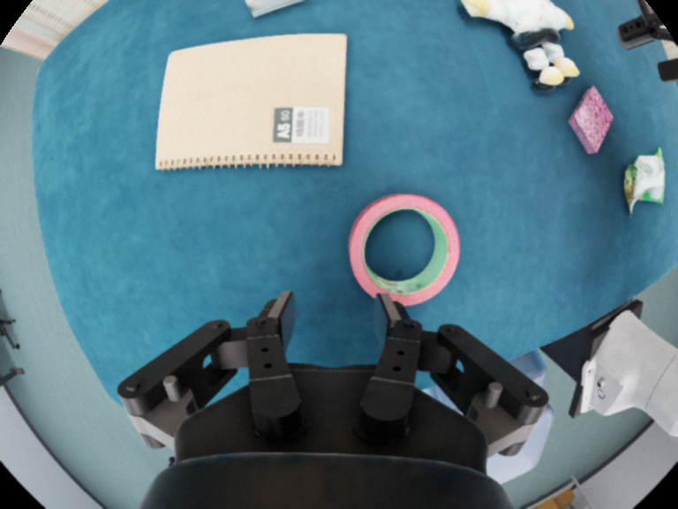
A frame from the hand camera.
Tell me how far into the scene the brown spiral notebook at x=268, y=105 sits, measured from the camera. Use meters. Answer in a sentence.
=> The brown spiral notebook at x=268, y=105 appears at a camera distance of 0.241 meters.
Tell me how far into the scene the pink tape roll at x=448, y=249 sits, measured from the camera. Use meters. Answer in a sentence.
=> The pink tape roll at x=448, y=249 appears at a camera distance of 0.240 meters.
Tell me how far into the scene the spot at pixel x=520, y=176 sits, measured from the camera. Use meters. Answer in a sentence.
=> The spot at pixel x=520, y=176 appears at a camera distance of 0.258 meters.
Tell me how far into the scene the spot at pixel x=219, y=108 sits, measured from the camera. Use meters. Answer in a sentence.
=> The spot at pixel x=219, y=108 appears at a camera distance of 0.240 meters.
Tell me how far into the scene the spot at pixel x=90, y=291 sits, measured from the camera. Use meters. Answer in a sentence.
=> The spot at pixel x=90, y=291 appears at a camera distance of 0.293 meters.
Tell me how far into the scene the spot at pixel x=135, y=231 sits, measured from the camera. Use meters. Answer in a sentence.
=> The spot at pixel x=135, y=231 appears at a camera distance of 0.274 meters.
